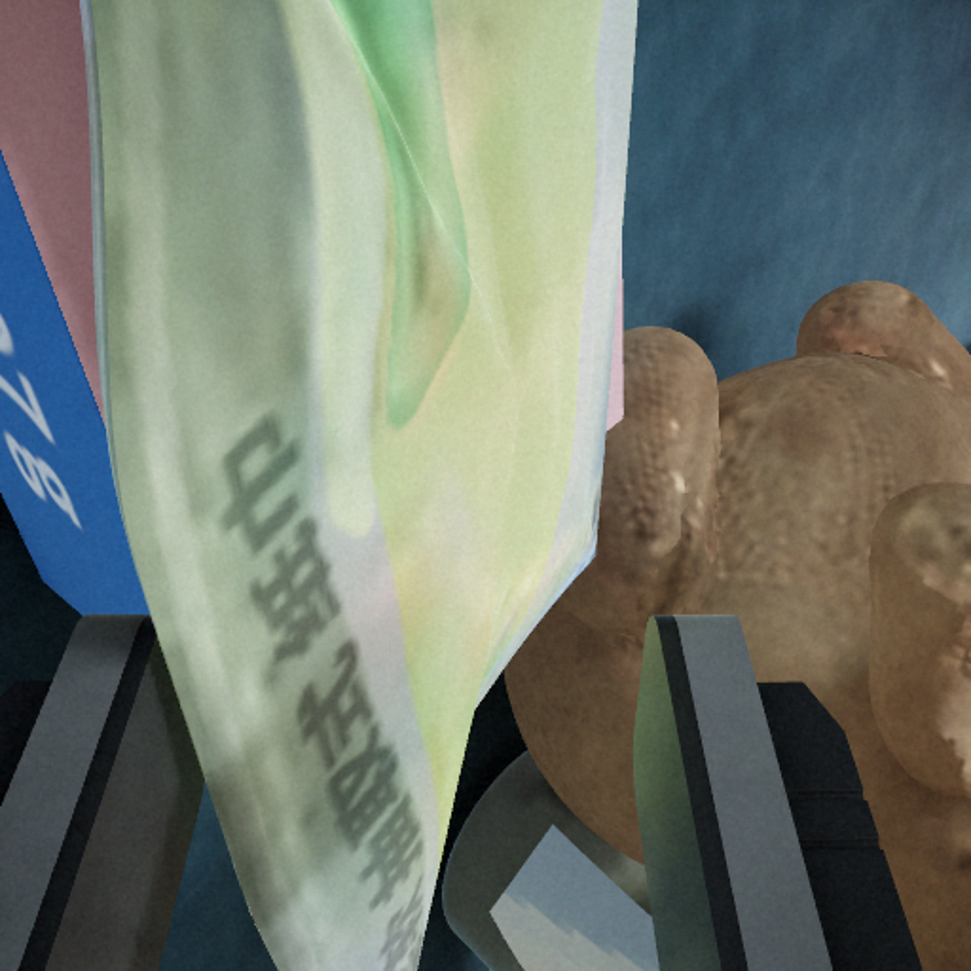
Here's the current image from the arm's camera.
the spot at pixel [539, 918] distance along gripper axis (inches): 2.8
the spot at pixel [36, 640] or the spot at pixel [4, 281] closer to end-of-arm tool: spot at pixel [4, 281]
lateral gap from the fingertips to the spot at pixel [539, 918] (inches): right 0.7
